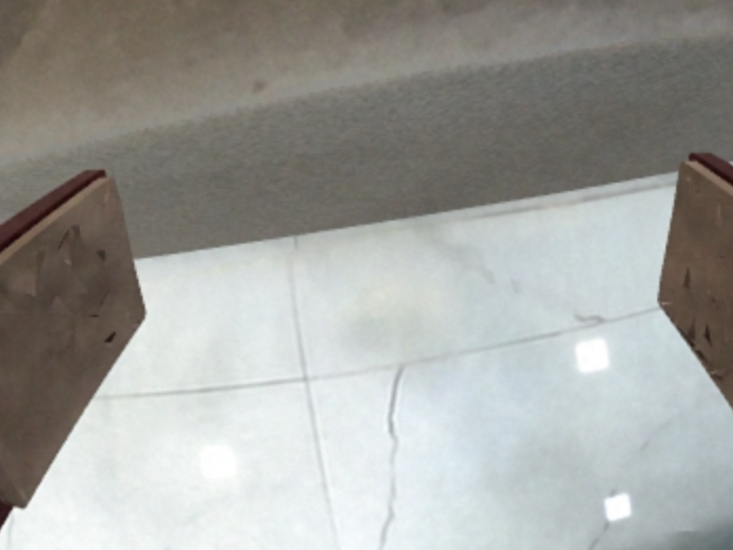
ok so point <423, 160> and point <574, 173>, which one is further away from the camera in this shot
point <574, 173>

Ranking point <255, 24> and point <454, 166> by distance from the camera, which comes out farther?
point <454, 166>

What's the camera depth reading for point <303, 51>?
34.1cm

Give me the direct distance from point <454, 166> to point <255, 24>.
25.4cm

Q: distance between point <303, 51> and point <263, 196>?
21.9cm

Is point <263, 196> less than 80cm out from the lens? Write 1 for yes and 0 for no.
1

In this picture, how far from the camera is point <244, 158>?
44.0cm

